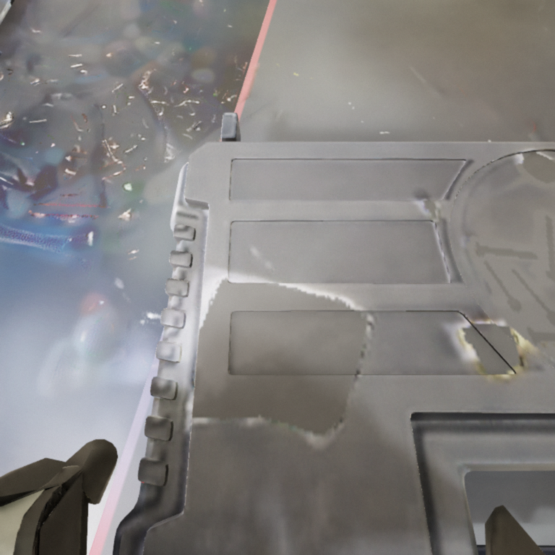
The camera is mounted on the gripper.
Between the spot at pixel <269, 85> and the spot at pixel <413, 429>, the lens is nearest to the spot at pixel <413, 429>.
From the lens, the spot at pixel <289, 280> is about 10.0 cm away.
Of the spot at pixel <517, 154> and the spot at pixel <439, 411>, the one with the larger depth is the spot at pixel <517, 154>.
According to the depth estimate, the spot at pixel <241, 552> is 7.3 cm from the camera.
